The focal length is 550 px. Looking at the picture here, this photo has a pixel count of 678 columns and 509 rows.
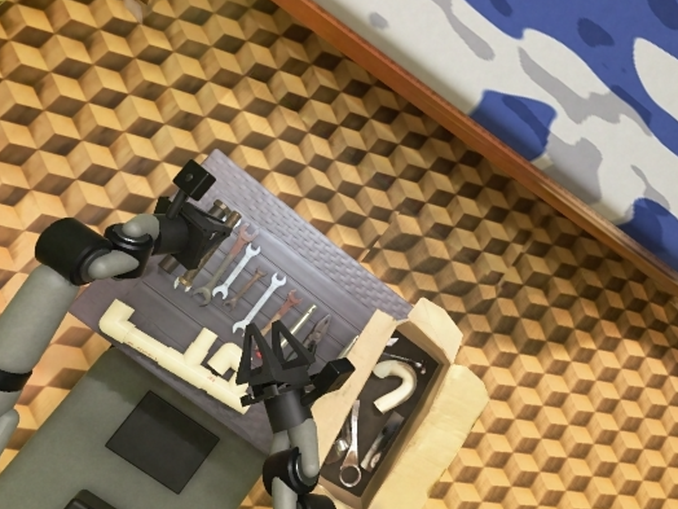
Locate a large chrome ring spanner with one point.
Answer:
(348, 459)

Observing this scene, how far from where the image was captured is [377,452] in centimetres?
103.7

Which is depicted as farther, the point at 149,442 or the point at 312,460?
the point at 149,442

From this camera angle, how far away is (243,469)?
1314 mm

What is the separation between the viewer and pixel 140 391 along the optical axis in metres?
1.298

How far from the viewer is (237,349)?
1.095 m

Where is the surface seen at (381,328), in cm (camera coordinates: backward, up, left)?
(-98.9, -13.4, -7.6)

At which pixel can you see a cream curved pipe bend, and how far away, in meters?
(406,373), 1.064 meters

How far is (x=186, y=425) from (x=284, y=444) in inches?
26.08

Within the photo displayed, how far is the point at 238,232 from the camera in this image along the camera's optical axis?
115.4cm

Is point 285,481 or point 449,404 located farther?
point 449,404

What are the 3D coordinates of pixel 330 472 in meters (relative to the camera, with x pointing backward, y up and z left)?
(-1.040, -0.414, 0.016)

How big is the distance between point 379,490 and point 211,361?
0.401 meters

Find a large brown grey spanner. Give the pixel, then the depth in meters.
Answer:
(240,242), 1.151 meters

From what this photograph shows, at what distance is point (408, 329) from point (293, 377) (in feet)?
1.192

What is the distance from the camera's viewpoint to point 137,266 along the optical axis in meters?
0.709

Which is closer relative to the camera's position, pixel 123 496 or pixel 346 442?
pixel 346 442

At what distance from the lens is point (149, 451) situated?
1277 mm

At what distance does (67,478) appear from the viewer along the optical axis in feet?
4.089

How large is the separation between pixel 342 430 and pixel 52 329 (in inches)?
22.17

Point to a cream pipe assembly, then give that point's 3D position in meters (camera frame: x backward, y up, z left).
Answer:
(198, 373), at (-1.070, -0.228, 0.266)
